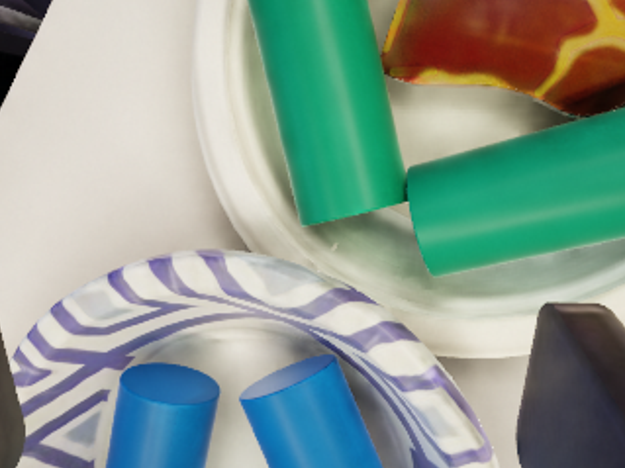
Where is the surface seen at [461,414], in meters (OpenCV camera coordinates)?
(0.035, 0.042, 0.151)

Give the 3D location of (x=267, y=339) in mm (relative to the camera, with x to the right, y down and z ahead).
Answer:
(-14, 32, 195)

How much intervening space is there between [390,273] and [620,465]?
12.4 centimetres

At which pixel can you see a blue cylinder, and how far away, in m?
(177, 418), 0.177 m

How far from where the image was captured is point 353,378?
189 mm

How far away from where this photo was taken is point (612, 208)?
146mm

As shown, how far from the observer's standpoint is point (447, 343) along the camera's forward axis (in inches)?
6.69

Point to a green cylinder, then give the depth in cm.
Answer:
(569, 187), 14.7 cm

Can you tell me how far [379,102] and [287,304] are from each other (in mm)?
53

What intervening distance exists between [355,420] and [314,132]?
0.250ft

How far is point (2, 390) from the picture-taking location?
0.07 meters

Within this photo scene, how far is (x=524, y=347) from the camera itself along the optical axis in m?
0.17

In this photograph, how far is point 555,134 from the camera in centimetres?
15.3

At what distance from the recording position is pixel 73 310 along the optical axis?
0.561ft

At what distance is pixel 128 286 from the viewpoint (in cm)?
16.6
